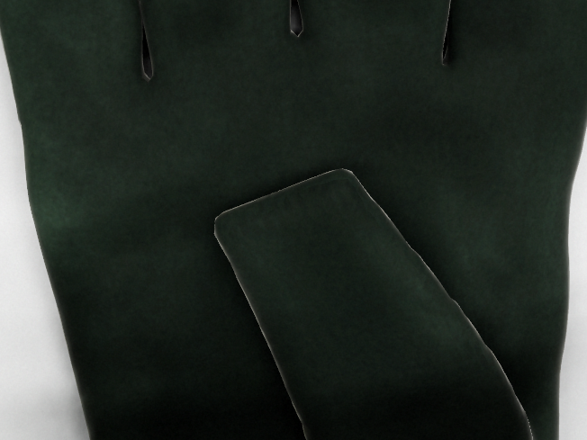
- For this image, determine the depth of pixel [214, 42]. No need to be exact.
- 12 cm
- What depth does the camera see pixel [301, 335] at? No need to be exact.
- 13 cm
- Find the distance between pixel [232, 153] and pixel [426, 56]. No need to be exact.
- 3 cm
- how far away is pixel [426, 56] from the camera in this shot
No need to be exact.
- 12 cm
